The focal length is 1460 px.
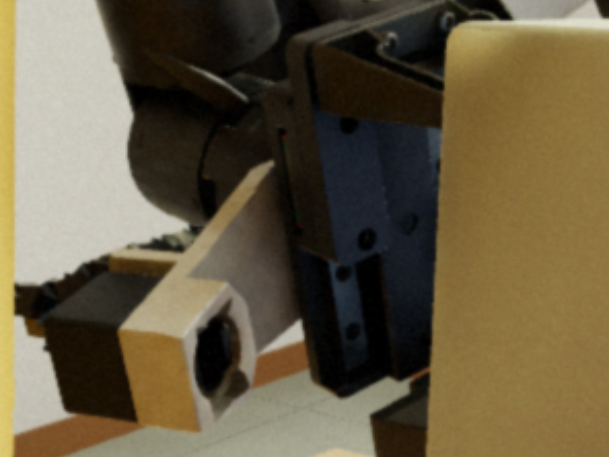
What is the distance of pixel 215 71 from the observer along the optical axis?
0.474m

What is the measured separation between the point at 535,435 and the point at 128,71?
23.6 centimetres

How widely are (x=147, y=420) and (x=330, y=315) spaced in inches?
3.25

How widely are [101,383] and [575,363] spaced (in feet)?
0.479

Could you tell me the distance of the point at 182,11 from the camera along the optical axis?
464 millimetres

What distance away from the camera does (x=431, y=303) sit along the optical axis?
0.455 m

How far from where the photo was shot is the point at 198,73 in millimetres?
470

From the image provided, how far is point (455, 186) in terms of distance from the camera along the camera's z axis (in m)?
0.298

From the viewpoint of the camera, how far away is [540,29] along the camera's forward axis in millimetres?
284

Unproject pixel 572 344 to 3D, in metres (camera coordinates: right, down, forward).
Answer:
(0.053, 0.023, 0.286)

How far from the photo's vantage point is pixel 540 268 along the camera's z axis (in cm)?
28.8

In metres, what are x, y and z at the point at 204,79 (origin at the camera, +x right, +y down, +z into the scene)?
(-0.032, -0.048, 0.471)

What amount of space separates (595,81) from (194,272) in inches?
5.89

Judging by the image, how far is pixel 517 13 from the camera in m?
0.579

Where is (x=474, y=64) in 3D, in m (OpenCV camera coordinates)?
(0.034, -0.033, 0.291)

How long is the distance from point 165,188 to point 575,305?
0.799ft

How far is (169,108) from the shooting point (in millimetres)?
505

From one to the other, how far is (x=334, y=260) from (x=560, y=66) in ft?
0.495
